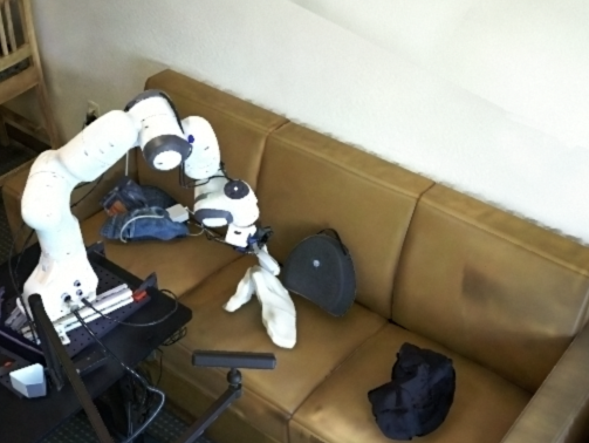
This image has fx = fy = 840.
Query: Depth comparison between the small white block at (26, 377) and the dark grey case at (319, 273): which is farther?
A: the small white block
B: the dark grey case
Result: B: the dark grey case
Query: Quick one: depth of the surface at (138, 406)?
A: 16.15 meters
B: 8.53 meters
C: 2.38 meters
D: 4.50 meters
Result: C: 2.38 meters
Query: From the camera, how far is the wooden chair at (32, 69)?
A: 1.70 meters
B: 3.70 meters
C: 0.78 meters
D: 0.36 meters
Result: B: 3.70 meters
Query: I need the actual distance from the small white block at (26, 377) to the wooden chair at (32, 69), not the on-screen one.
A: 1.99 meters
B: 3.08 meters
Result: A: 1.99 meters
